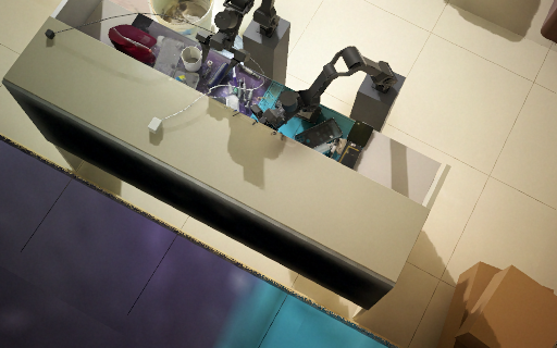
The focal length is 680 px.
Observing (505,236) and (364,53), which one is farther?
(364,53)

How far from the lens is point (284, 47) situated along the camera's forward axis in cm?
279.2

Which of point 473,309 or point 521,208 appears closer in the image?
point 473,309

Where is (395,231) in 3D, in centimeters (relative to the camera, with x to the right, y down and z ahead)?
(37.9, 18.5, 221.2)

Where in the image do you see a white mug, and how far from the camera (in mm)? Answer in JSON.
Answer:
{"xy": [187, 56], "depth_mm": 2585}

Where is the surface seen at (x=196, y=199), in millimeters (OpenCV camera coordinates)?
(-295, 92, 2453)

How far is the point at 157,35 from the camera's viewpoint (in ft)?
8.674

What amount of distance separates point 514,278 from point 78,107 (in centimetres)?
172.9

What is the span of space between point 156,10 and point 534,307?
2.198m

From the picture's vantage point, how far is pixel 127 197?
3.201 meters

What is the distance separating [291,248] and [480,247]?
1188 millimetres

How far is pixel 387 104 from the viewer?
2.581m

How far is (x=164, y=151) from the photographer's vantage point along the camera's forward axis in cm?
227.8

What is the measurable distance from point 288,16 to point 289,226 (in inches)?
65.50

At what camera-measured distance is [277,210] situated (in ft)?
7.293

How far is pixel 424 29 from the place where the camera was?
3544 millimetres

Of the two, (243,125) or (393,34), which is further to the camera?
(393,34)

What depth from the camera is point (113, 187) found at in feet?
10.546
